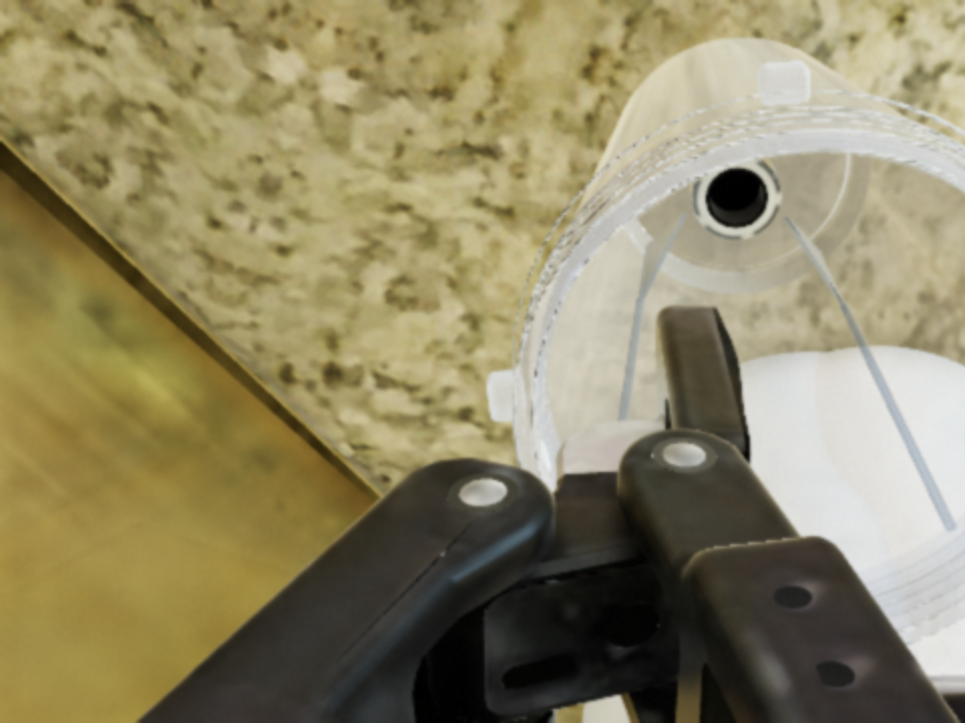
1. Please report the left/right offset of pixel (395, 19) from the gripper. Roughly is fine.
Maybe 3 in left.
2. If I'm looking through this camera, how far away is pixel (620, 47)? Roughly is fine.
It's 14 in away.
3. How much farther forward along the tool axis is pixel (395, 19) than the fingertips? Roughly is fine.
Still 8 in.
